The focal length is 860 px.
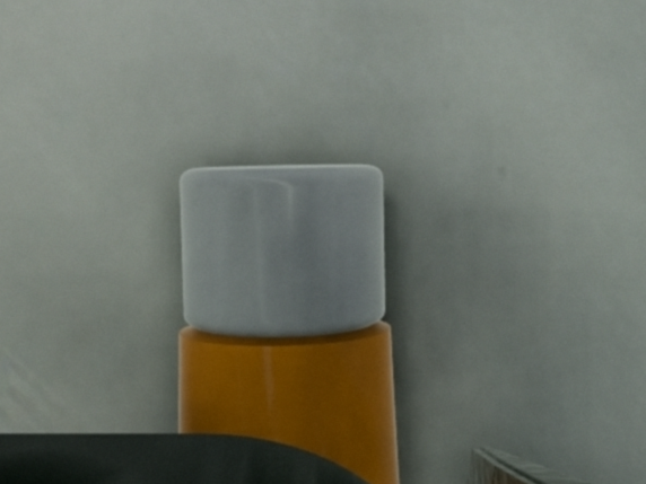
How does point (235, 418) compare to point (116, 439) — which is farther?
point (235, 418)

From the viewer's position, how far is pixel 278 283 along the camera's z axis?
131 millimetres

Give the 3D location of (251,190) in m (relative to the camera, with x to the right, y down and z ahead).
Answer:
(-0.011, -0.008, 0.130)

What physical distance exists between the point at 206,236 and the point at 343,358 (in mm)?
28

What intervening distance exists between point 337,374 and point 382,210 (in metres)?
0.027

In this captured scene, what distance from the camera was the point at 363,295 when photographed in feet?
0.445

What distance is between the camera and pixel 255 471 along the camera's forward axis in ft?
0.062

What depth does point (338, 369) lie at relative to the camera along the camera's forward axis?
0.134 m

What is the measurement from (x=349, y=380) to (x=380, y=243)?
0.022m

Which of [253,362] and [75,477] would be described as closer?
[75,477]

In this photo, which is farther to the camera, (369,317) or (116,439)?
(369,317)

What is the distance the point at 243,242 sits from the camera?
0.131m

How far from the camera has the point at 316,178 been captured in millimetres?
130

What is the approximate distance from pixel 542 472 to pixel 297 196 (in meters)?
0.052

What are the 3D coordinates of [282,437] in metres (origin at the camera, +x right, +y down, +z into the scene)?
(-0.006, 0.030, 0.134)

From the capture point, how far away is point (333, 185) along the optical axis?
13.1 cm

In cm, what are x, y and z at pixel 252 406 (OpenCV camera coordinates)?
(-1.1, 2.5, 13.4)

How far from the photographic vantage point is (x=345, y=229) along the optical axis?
0.435ft

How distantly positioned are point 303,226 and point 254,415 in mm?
30

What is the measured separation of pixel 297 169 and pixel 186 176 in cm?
1.9

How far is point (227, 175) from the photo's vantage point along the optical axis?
0.429ft
